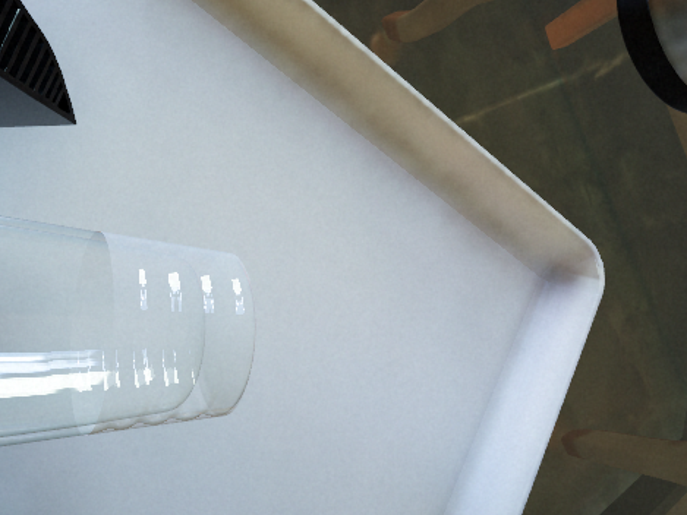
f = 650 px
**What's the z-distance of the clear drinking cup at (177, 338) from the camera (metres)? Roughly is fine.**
around 0.16 metres

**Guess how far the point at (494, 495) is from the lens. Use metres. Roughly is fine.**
around 0.26 metres

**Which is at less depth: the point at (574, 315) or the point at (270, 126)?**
the point at (270, 126)

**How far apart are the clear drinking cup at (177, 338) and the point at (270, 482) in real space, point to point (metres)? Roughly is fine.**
around 0.09 metres

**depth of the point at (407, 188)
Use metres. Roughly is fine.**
around 0.26 metres

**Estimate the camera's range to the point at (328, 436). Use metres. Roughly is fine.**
around 0.24 metres

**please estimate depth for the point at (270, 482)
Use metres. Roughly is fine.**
around 0.23 metres

